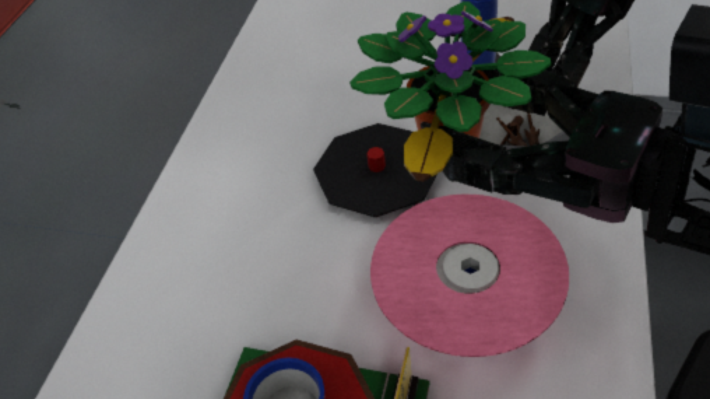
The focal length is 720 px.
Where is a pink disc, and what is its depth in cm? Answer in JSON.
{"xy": [475, 317], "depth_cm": 67.9}
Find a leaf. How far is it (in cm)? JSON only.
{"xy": [425, 160], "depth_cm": 51.5}
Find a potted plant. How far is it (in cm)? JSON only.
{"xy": [421, 95], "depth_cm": 53.2}
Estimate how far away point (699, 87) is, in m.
0.423
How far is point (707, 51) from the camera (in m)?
0.407
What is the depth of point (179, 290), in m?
0.812
